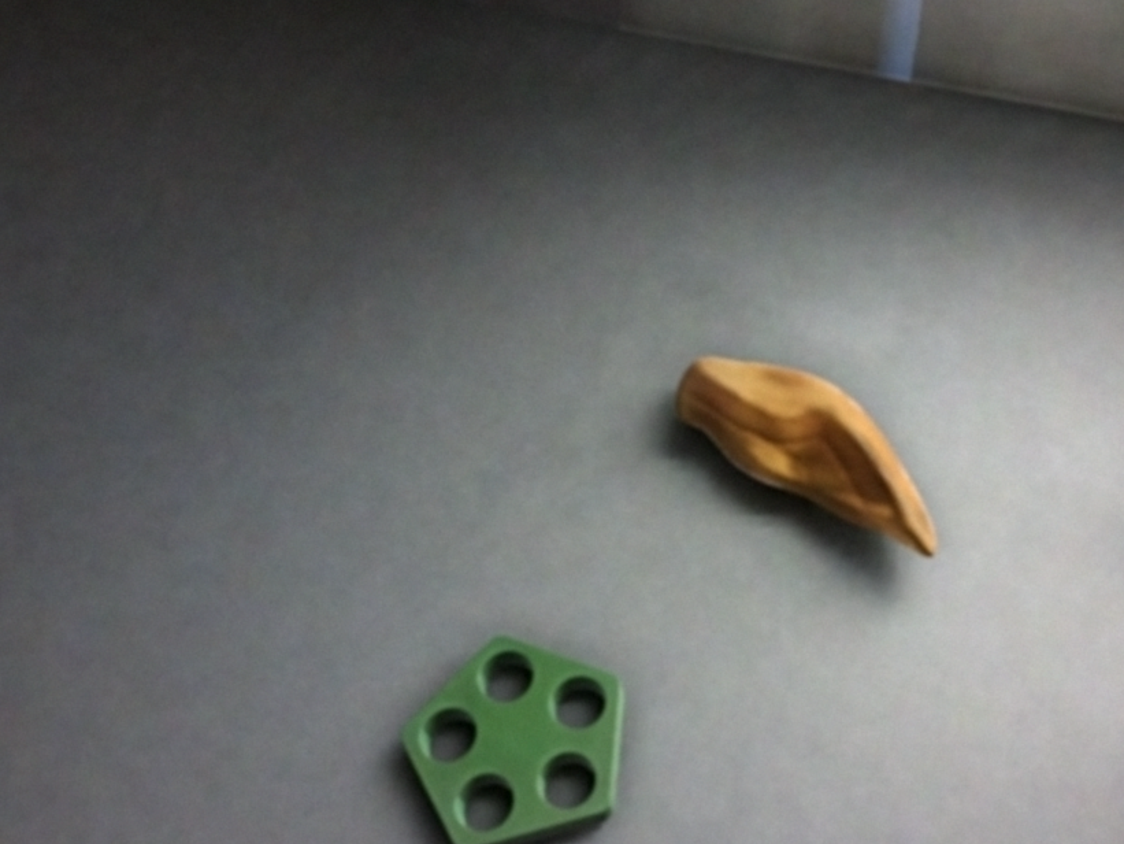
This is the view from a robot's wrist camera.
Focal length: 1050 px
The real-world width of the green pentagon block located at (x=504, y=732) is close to 4.9 cm.
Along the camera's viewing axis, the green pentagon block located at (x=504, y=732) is 24.1 cm out.
